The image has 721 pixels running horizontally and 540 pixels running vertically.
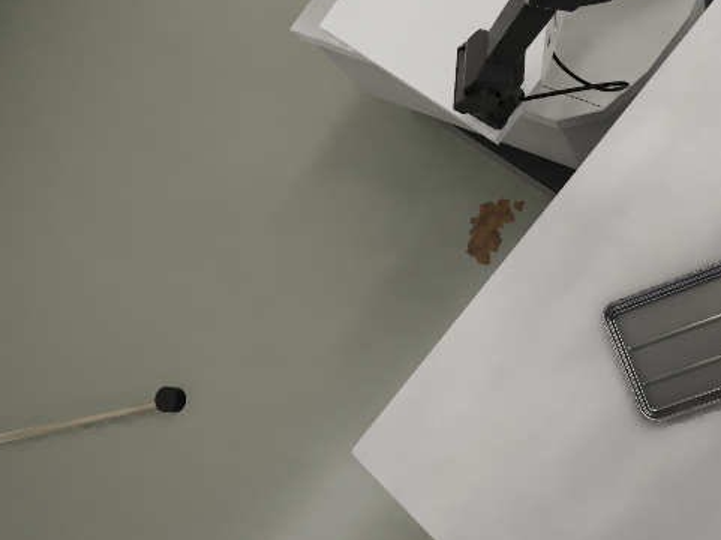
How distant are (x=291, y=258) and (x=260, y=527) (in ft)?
2.232

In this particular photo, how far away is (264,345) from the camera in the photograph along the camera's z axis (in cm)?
218.9

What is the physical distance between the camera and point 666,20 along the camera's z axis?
1.389m

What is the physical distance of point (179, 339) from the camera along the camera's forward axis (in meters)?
2.295

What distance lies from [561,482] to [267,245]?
136.4cm

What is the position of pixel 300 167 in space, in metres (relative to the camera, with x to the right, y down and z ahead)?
(-0.162, -0.277, 2.248)

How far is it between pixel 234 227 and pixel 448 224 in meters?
0.613

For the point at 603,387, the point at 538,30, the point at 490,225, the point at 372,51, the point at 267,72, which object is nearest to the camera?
the point at 538,30

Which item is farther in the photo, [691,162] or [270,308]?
[270,308]

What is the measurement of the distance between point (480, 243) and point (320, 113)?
1.945ft

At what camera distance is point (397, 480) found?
1.093 m

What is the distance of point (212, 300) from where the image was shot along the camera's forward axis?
227.7cm

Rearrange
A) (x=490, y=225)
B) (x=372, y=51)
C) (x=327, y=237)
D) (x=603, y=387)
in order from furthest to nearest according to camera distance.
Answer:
(x=327, y=237) → (x=490, y=225) → (x=372, y=51) → (x=603, y=387)

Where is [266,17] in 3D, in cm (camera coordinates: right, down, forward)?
(-27.2, -72.6, 238.7)

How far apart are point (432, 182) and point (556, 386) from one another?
1.117 m

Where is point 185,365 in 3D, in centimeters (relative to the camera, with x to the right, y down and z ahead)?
(-47.3, 25.6, 227.2)

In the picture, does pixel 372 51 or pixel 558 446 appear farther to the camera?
pixel 372 51

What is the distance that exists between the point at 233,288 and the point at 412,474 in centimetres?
126.1

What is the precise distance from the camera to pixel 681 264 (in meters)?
1.004

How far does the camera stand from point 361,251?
6.989ft

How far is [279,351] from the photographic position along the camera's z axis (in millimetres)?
2168

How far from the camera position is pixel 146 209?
2.423 m

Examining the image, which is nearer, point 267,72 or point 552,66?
point 552,66
